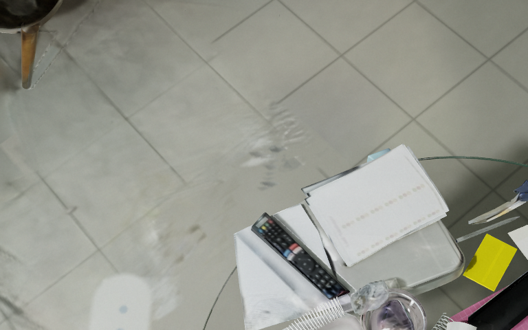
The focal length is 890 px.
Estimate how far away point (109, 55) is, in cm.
280.1
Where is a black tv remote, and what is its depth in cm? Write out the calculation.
Location: (322, 276)
Edge pixels: (257, 220), (339, 296)
Size in pixels = sqrt((339 - 257)^2 + (296 - 220)^2) = 112 px
Actual size: about 20.1 cm
Depth = focal length * actual size / size in pixels = 890 * 20.1 / 112 = 159.7 cm
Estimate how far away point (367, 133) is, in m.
2.586
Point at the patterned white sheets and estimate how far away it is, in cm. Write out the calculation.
Location: (372, 199)
Edge pixels: (323, 228), (427, 174)
Size in pixels = sqrt((427 - 323)^2 + (228 - 174)^2) = 117 px
Actual size: about 21.6 cm
Depth = focal length * actual size / size in pixels = 890 * 21.6 / 117 = 164.3 cm
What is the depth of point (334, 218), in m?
1.593
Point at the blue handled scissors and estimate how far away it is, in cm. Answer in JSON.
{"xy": [518, 199], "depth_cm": 163.6}
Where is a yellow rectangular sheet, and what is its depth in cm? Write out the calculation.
Location: (491, 267)
Edge pixels: (475, 253), (505, 270)
Size in pixels = sqrt((505 - 475)^2 + (270 - 253)^2) = 34 px
Actual size: about 6.0 cm
Depth = focal length * actual size / size in pixels = 890 * 6.0 / 34 = 157.1 cm
